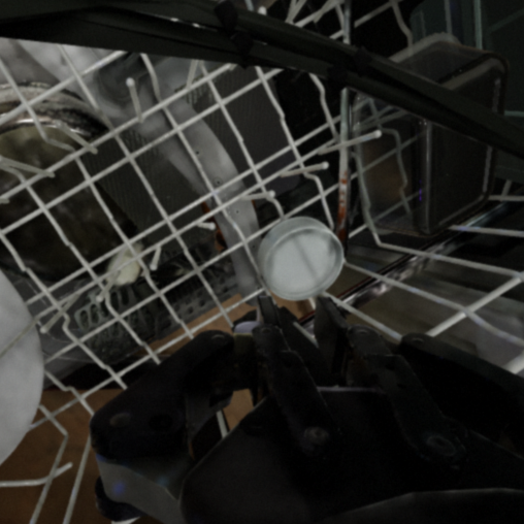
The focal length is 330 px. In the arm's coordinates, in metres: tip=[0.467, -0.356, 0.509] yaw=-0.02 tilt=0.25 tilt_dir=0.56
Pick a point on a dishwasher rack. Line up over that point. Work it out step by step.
Dishwasher rack: at (141, 93)
Where the gripper would land: (194, 237)
Offset right in the image ~ -0.077 m
Offset up in the image ~ 0.144 m
Image right, in the arm's axes = (cos(yaw), sin(yaw)) = (cos(-0.02), sin(-0.02)) = (1.000, -0.020)
Image up, in the arm's axes = (-sin(yaw), cos(yaw)) = (0.020, 1.000)
Move = offset right * image right + offset up * image up = -0.077 * (1.000, -0.020) + 0.144 * (0.020, 1.000) = (-0.074, 0.146) m
Target = tip + move = (0.467, -0.356) + (-0.074, 0.146) = (0.393, -0.210) m
Distance to move = sqrt((-0.074)**2 + 0.146**2) = 0.164 m
Lined up already (within 0.02 m)? 0.164 >= 0.02, so no
